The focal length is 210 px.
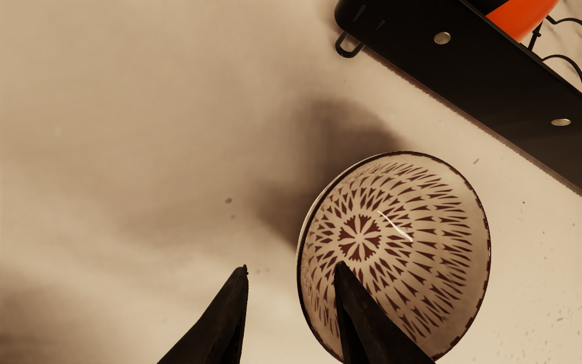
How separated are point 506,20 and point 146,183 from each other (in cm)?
23.2

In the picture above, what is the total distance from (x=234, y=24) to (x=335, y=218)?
149 mm

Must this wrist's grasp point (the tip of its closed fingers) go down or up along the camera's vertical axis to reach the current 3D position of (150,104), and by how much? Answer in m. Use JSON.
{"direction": "up", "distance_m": 0.092}

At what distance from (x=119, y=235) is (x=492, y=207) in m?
0.297

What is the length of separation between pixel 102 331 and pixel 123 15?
0.644 feet

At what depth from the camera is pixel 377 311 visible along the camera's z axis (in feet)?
0.219

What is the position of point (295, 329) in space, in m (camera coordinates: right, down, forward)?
(0.003, 0.109, 0.159)

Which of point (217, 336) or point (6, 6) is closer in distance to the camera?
point (217, 336)

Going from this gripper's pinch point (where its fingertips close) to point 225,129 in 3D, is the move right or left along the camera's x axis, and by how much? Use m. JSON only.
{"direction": "left", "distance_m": 0.044}

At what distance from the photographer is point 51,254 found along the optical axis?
0.418 ft

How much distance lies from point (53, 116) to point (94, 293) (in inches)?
4.27

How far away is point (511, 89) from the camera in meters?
0.124

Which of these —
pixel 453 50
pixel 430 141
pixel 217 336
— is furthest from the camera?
pixel 430 141

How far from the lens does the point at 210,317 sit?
66mm

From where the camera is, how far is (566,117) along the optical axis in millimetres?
126

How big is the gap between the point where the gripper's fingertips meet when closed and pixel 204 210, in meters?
0.077

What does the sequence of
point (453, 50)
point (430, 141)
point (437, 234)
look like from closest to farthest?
point (453, 50) < point (437, 234) < point (430, 141)

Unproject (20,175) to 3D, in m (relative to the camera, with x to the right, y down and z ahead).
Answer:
(-0.156, -0.004, 0.124)

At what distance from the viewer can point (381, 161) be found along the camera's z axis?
11.0 centimetres

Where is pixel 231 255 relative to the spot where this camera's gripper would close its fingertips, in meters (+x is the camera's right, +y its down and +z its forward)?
(-0.041, 0.008, 0.049)

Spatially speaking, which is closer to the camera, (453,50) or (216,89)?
(453,50)

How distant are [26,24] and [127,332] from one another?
7.56 inches

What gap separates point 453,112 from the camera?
18.5 cm

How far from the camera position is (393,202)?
15.0 cm

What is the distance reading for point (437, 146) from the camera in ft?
0.599

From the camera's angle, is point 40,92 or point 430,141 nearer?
point 40,92

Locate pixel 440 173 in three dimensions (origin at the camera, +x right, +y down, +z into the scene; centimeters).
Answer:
(8.3, -0.5, 11.9)
